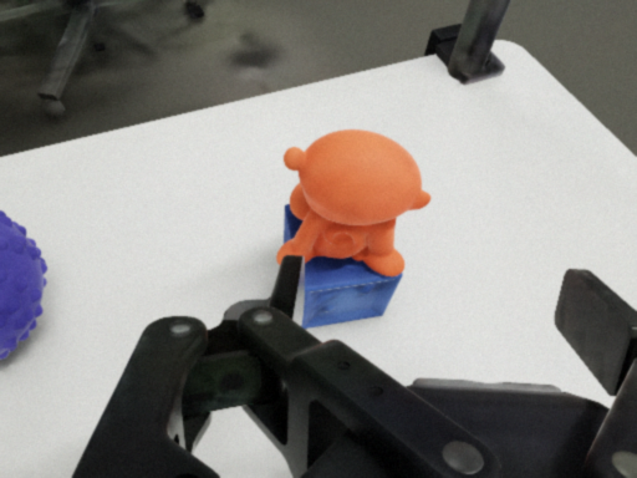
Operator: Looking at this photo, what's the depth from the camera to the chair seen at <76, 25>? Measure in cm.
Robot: 137.3
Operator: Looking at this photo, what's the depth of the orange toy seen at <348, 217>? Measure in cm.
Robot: 19.1
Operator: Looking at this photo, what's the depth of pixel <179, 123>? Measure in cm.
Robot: 36.0
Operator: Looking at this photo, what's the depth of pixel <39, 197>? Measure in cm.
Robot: 31.4
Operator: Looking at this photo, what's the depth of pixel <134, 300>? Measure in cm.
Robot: 28.0
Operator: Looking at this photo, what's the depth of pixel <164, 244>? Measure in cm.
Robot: 30.2
